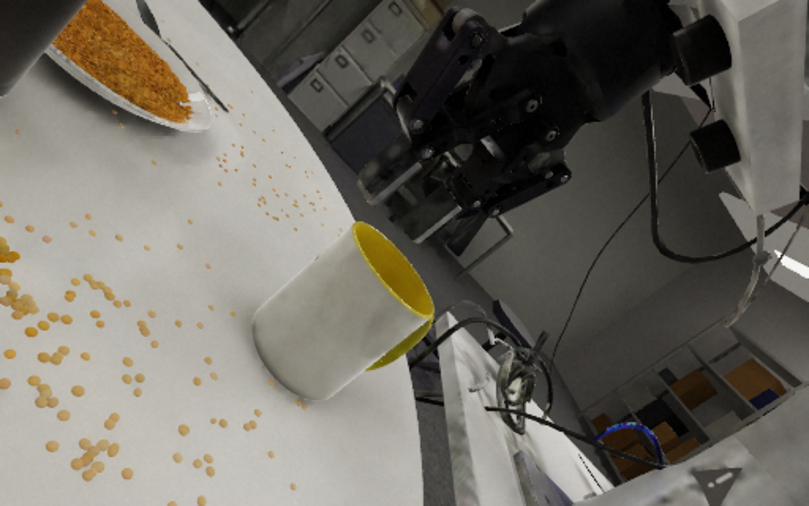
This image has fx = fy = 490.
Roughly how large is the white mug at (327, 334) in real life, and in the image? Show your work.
Physical span ≈ 12.6 cm
Edge pixels: (276, 380), (409, 262)
Span in pixels = √((409 − 276)² + (380 − 262)²) = 178 px
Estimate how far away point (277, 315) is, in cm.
31.4
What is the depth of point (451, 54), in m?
0.224
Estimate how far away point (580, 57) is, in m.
0.230
